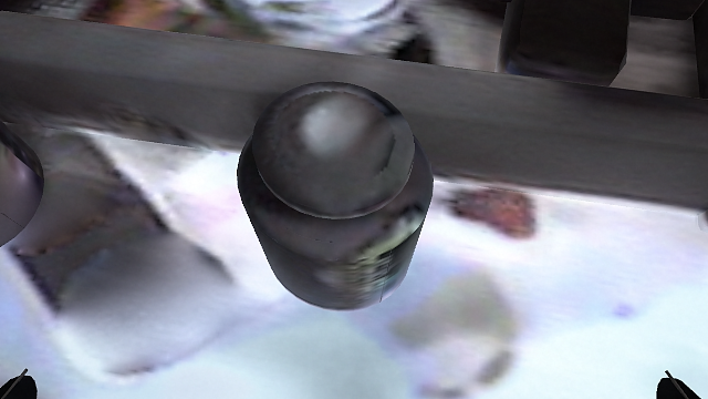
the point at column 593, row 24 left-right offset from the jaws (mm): 82 to the right
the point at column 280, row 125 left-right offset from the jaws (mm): 16 to the left
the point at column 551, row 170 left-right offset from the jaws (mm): 70 to the right
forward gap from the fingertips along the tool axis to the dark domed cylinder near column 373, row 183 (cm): 3.7
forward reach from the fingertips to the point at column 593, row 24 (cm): 12.1
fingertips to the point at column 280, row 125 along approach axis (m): 0.049
